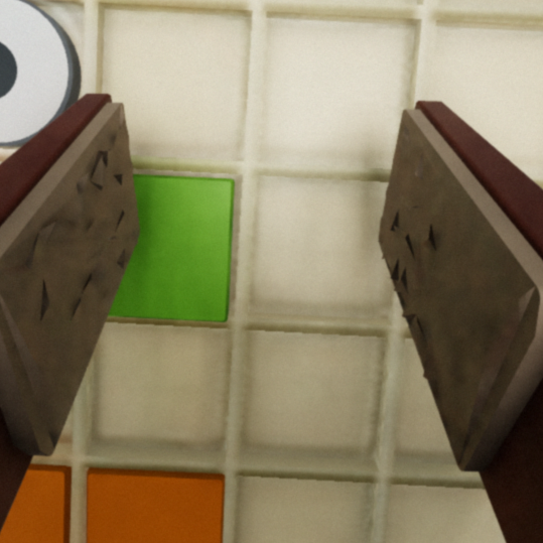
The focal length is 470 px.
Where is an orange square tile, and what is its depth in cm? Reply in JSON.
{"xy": [141, 517], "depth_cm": 8.9}
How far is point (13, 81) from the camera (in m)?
0.082
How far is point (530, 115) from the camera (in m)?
0.086
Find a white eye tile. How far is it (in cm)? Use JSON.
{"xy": [32, 74], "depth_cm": 8.2}
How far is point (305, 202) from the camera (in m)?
0.088
